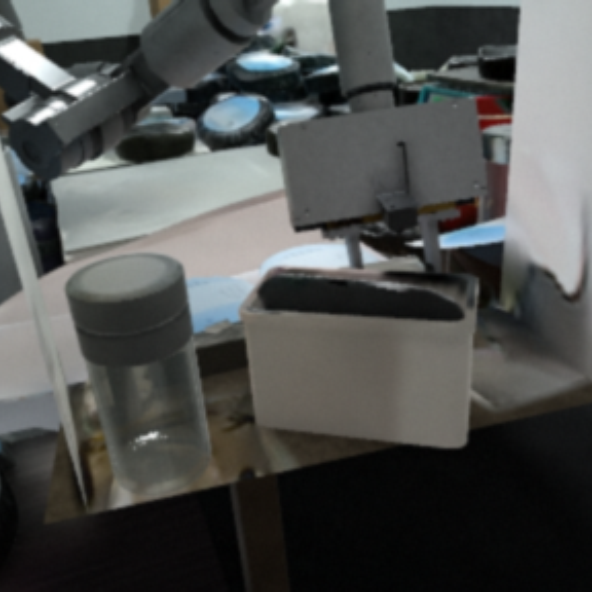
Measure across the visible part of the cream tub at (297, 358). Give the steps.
Physical size ~ 16.3 cm
Opposite edges: (247, 346), (472, 362)
Size in pixels = sqrt((472 - 247)**2 + (362 - 346)**2) = 226 px
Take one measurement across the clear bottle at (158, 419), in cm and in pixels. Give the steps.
Physical size ~ 7.1 cm
Opposite edges: (102, 431), (205, 410)
Size in pixels = sqrt((205 - 102)**2 + (431 - 410)**2) = 105 px
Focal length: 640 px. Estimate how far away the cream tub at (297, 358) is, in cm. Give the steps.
Distance from the camera = focal length * physical size / size in pixels = 640 * 16.3 / 226 = 46.2 cm
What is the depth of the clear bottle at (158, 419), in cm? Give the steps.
Distance from the camera = focal length * physical size / size in pixels = 640 * 7.1 / 105 = 43.3 cm
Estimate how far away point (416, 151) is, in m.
0.526
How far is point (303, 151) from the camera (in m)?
0.517
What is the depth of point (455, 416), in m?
0.457
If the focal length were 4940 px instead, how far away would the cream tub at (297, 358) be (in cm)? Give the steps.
Distance from the camera = focal length * physical size / size in pixels = 4940 * 16.3 / 226 = 356.3 cm
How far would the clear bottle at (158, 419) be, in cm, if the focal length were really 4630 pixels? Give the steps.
Distance from the camera = focal length * physical size / size in pixels = 4630 * 7.1 / 105 = 313.1 cm
